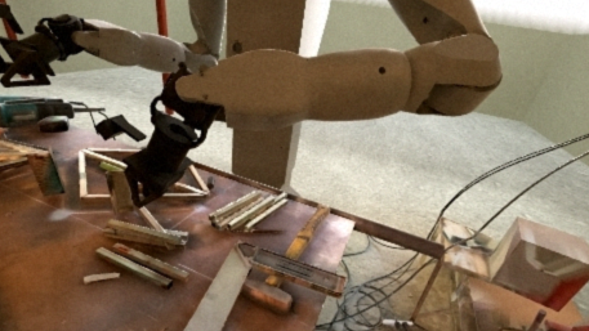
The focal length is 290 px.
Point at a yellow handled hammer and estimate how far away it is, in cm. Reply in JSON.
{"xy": [257, 293], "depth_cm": 45.1}
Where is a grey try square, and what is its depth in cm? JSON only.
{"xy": [233, 273], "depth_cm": 46.9}
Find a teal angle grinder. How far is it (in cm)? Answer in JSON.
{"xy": [57, 108], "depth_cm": 94.4}
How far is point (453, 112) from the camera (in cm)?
48.6
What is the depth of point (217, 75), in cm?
37.5
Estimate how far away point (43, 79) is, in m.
0.610
